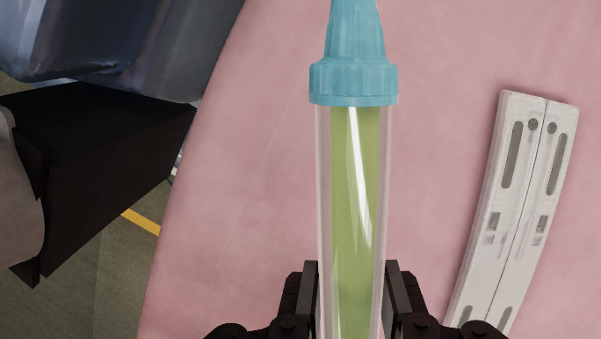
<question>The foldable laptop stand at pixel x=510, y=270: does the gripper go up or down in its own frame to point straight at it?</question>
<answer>down</answer>
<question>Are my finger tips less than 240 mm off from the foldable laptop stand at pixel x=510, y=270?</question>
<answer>yes</answer>
